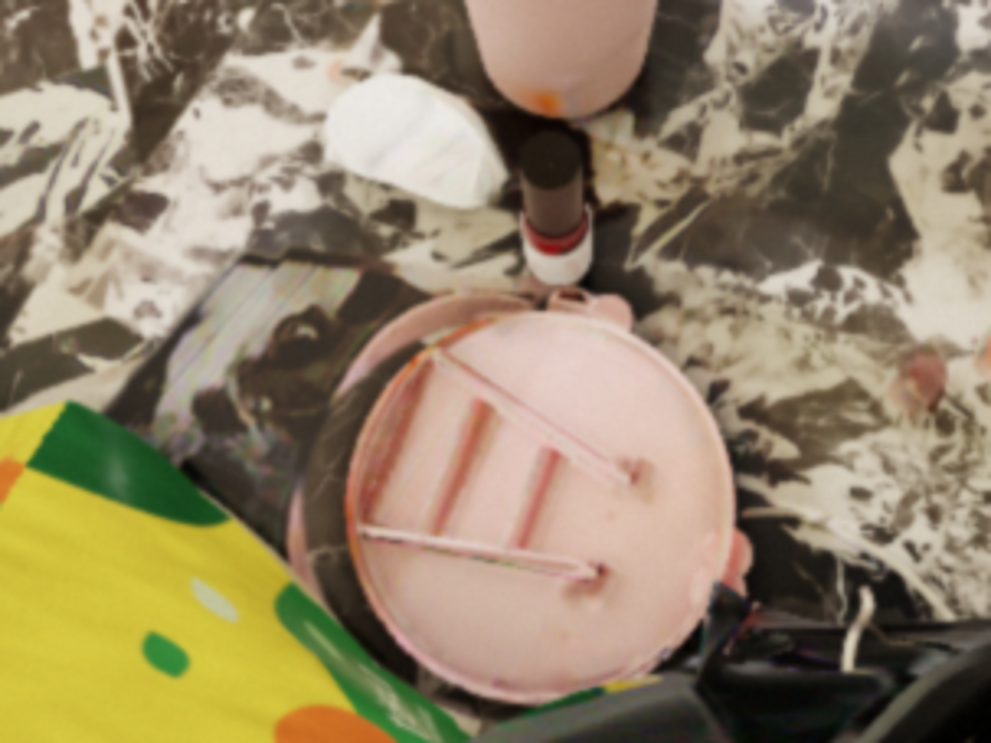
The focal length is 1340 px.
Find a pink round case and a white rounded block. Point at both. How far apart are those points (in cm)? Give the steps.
Pink round case: at (515, 558), depth ≈ 47.5 cm
White rounded block: at (452, 139), depth ≈ 51.4 cm
Difference across the image ≈ 15.3 cm
Depth difference = 51.4 − 47.5 = 3.9 cm
Distance = √(difference across the image² + depth difference²) = √(15.3² + 3.9²) = 15.8 cm
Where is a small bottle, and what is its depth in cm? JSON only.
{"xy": [544, 224], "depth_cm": 45.1}
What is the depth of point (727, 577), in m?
0.473
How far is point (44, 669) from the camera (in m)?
0.422
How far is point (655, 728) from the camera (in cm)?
41.0
